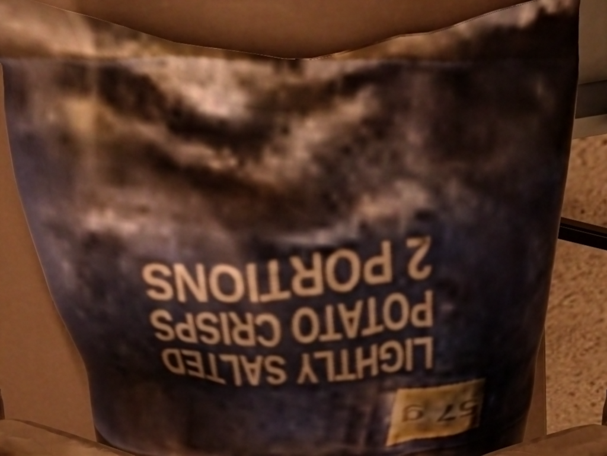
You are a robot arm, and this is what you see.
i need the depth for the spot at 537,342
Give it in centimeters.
Looks like 16.4 cm.
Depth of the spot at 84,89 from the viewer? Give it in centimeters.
13.4 cm.
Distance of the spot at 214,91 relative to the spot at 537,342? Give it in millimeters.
Around 98 mm, point to point.
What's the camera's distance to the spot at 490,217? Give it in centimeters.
The spot at 490,217 sits about 14.6 cm away.
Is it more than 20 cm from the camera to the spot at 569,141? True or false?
False
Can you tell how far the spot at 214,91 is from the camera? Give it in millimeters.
Maybe 142 mm.
